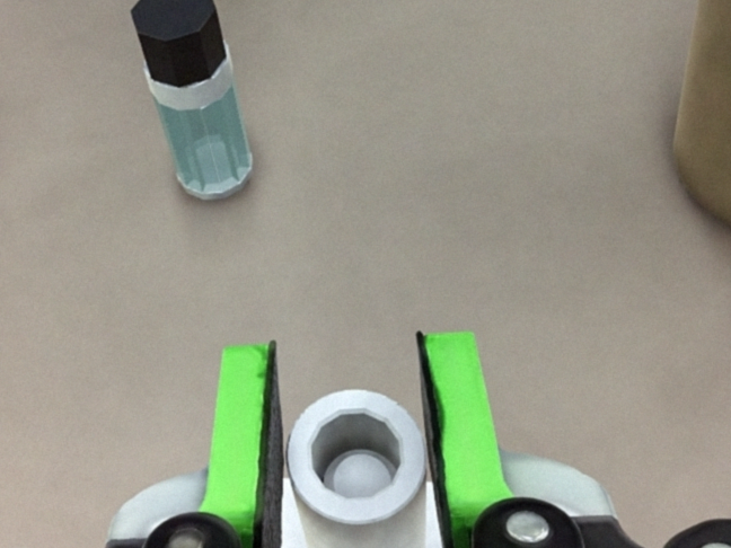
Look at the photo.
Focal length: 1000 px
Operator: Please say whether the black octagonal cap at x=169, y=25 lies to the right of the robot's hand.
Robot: no
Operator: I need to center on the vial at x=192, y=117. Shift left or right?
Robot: left
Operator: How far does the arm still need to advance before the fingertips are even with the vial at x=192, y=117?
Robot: 15.8 centimetres
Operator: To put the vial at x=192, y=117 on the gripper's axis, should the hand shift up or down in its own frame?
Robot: down
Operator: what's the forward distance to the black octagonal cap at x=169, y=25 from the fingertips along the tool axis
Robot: 14.7 centimetres
